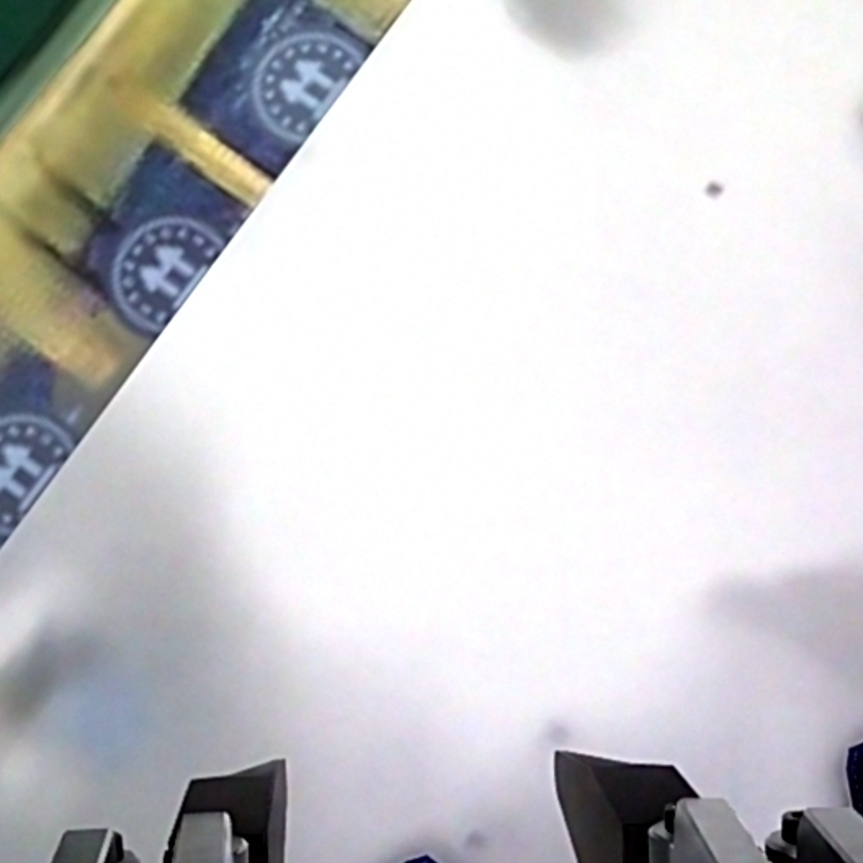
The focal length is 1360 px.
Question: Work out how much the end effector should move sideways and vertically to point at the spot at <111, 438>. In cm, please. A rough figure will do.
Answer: 7 to the left / 5 up

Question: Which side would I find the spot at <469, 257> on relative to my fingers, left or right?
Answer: right

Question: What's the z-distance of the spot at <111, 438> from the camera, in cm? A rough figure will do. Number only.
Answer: 33

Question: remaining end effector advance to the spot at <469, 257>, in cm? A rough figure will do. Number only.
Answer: 12

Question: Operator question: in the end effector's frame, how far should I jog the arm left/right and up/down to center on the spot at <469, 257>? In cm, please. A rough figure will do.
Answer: 2 to the right / 10 up

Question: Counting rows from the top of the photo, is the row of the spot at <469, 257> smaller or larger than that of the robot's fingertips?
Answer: smaller

